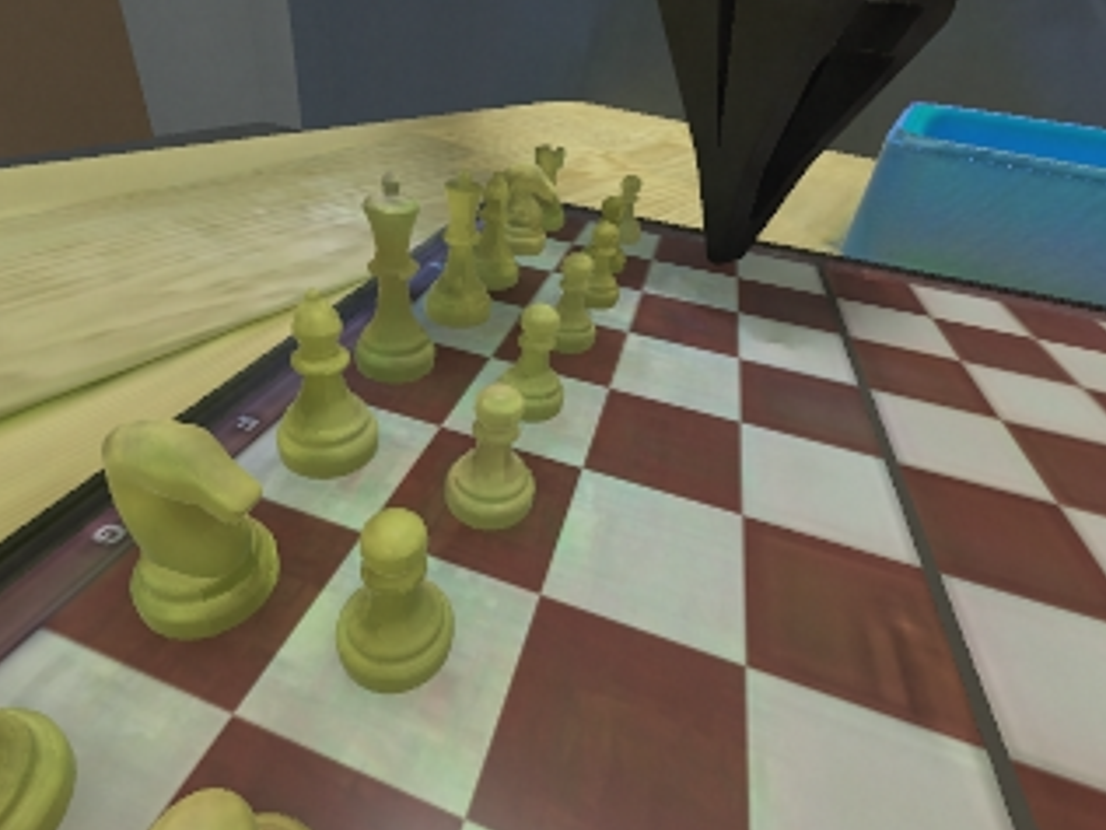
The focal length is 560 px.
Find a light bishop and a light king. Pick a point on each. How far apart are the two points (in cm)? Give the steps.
Light bishop: at (323, 422), depth ≈ 8.1 cm
Light king: at (390, 330), depth ≈ 10.3 cm
Difference in the image plane ≈ 1.6 cm
Depth difference = 10.3 − 8.1 = 2.2 cm
Total distance = √(difference in the image plane² + depth difference²) = √(1.6² + 2.2²) = 2.7 cm
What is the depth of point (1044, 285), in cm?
20.5
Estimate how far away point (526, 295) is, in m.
0.144
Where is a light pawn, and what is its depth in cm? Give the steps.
Pixel: (386, 653)
Edge pixels: (346, 600), (448, 600)
Apparent size = 448 − 346 = 102 px
True size ≈ 1.1 cm
Distance from the camera = focal length × true size / apparent size = 560 × 1.1 / 102 = 6.0 cm
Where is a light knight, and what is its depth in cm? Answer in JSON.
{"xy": [190, 516], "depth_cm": 5.8}
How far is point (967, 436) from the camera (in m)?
0.110
